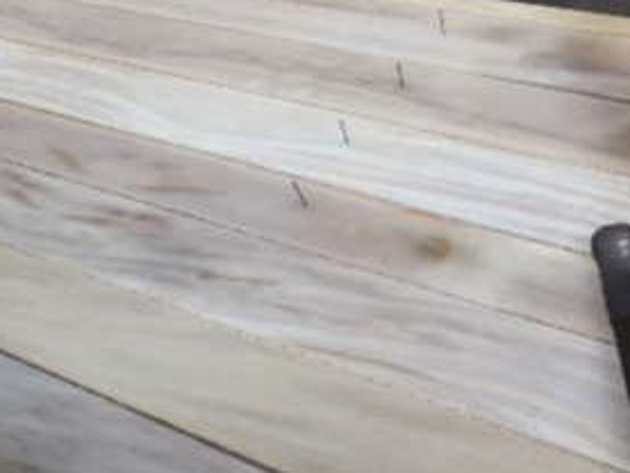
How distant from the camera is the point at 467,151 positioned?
63.3 cm

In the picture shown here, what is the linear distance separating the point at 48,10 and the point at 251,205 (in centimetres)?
38.9

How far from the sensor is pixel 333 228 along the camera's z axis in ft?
2.004

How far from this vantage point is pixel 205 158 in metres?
0.698

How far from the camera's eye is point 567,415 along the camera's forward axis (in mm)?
468

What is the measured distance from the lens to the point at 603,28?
0.696m

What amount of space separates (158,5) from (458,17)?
0.284 meters

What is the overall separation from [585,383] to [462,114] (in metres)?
0.247

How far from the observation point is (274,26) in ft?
2.650

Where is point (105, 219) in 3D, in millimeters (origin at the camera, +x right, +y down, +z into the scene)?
(-141, -11, 674)

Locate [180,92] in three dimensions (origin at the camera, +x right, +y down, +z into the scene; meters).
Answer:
(-0.103, -0.113, 0.768)

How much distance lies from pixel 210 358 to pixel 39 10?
1.642 ft

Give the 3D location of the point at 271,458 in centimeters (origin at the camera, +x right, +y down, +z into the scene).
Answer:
(-2.2, 11.5, 49.6)

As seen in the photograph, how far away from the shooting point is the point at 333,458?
48.6cm

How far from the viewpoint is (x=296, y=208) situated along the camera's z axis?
2.080ft

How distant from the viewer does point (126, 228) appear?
0.662 m

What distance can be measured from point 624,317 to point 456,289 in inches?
4.20

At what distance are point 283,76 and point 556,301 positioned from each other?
0.321m
